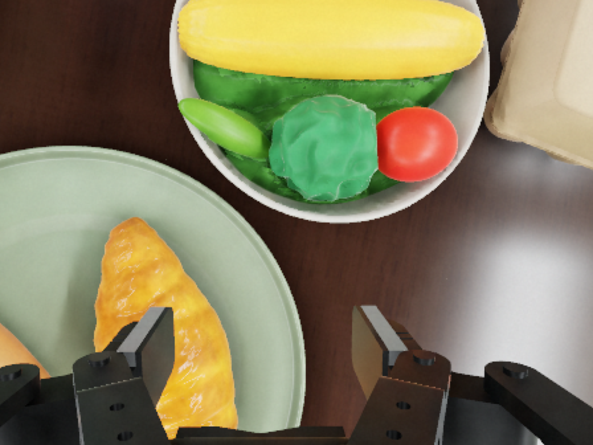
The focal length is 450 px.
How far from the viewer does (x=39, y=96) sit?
25.5 centimetres

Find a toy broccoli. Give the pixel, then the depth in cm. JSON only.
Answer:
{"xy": [311, 133], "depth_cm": 21.0}

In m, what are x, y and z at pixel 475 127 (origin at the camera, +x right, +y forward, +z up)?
(0.094, 0.243, 0.050)

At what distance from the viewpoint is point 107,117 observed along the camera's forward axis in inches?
10.36

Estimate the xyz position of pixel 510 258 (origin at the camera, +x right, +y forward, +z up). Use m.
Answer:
(0.147, 0.321, -0.025)

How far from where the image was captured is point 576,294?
0.332 meters

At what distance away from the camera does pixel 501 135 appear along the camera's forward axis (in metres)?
0.305

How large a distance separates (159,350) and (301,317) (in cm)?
16.5

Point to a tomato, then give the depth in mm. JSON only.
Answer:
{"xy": [421, 151], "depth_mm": 225}

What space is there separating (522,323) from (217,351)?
216mm

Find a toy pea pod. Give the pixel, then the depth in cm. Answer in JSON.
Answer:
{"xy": [229, 138], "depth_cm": 21.5}

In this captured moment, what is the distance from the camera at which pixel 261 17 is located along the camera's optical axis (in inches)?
8.07

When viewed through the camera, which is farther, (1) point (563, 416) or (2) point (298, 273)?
(2) point (298, 273)

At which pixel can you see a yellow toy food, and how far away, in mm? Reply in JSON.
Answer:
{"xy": [392, 35], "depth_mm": 218}

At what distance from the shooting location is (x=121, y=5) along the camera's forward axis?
26.6 cm

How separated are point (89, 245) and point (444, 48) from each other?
0.222 metres

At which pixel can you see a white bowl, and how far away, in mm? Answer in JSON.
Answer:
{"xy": [471, 81], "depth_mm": 254}

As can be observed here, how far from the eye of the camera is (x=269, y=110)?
24.8 centimetres

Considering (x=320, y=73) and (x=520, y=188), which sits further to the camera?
(x=520, y=188)

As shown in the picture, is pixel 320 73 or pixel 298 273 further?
pixel 298 273

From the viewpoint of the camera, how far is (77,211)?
0.820ft

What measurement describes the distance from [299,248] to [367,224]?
0.048m
